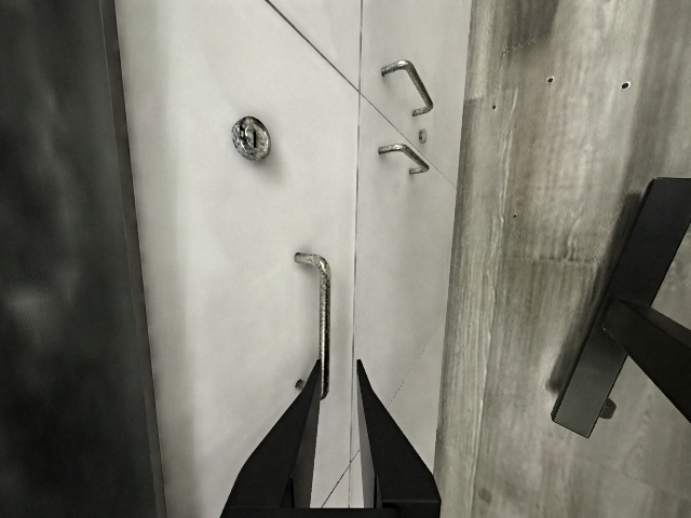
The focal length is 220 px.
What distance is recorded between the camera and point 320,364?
0.479ft

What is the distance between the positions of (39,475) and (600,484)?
1.119 m

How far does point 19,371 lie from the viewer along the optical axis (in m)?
0.064

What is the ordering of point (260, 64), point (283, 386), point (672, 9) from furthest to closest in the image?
1. point (672, 9)
2. point (283, 386)
3. point (260, 64)

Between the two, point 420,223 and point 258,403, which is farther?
point 420,223

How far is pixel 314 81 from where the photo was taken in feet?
0.524

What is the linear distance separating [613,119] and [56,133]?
0.929 metres

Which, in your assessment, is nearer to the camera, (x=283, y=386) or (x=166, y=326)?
(x=166, y=326)

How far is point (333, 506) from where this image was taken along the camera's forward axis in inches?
9.28

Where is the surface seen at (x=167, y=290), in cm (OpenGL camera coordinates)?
(-7.9, -1.4, -9.9)

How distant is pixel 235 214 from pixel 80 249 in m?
0.060

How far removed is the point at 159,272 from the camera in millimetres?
96

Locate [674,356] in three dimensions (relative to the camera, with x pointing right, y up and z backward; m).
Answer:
(0.458, -0.136, -0.309)

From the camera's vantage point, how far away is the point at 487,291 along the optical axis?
726 millimetres

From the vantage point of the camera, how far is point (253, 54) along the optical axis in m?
0.121

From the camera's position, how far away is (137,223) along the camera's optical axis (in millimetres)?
89

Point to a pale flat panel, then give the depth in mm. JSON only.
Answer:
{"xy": [341, 495], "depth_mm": 249}

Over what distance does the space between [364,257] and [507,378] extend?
31.20 inches

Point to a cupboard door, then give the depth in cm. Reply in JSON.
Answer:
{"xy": [398, 50], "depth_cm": 26.5}
